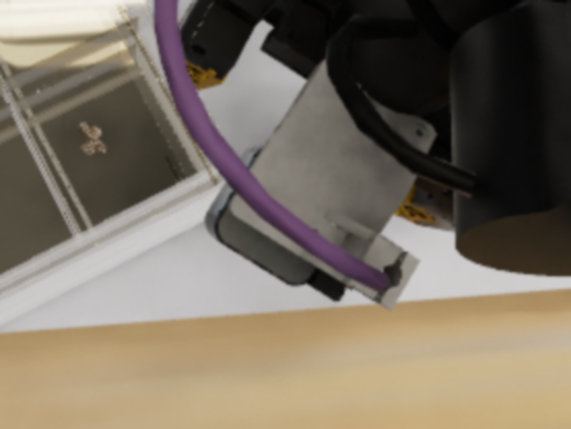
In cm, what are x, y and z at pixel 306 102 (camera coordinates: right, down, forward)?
(0.7, -4.0, 29.6)

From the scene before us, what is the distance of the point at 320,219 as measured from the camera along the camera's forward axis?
29.8cm

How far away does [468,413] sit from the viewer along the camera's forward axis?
0.45 meters

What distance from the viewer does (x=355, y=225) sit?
0.29 metres

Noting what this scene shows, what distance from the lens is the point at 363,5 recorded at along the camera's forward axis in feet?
0.97

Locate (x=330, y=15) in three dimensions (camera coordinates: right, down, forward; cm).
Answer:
(1.7, -7.7, 31.9)

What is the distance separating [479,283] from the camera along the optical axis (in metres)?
0.45

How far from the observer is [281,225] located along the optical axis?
0.22 metres

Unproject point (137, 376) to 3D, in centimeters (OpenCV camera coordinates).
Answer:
(-7.5, 8.1, 41.8)

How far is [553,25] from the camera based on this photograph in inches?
8.34

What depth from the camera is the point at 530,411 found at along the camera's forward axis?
46.2 centimetres

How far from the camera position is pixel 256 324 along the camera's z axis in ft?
1.43
